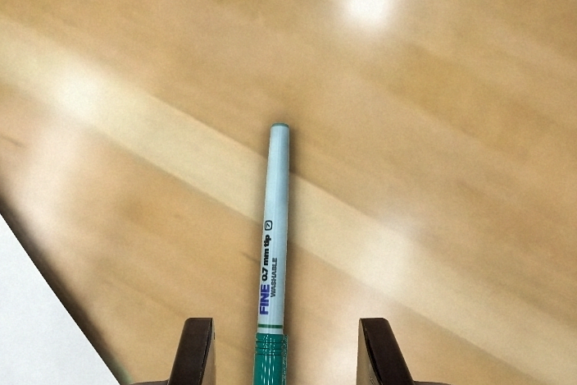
Q1. How far do the fingertips need to slide left or right to match up with the spot at pixel <267, 228>?
A1. left by 0.4 cm

Q2. Vertical misalignment, gripper frame, to the spot at pixel <277, 139>: how much and which way?
A2. up by 2.8 cm

Q3. Is the gripper going to be short of the marker located at <275, 313> even after moving 20 cm in the direction it points?
A3. no

Q4. What forward distance along the gripper's axis separates the fingertips from the spot at pixel <277, 139>?
A4. ~12.6 cm

